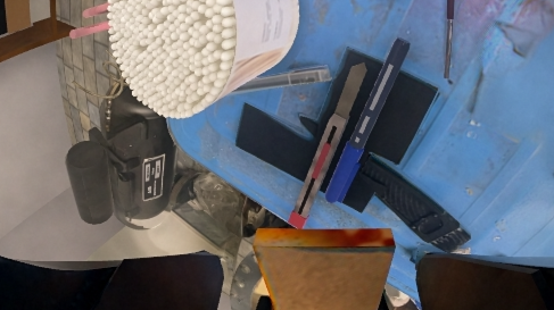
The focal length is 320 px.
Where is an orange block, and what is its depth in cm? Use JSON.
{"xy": [319, 266], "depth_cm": 9.0}
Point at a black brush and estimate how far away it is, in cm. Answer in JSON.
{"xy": [430, 221], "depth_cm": 21.2}
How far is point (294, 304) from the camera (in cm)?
10.0
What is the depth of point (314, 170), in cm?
22.8
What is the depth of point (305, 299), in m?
0.098
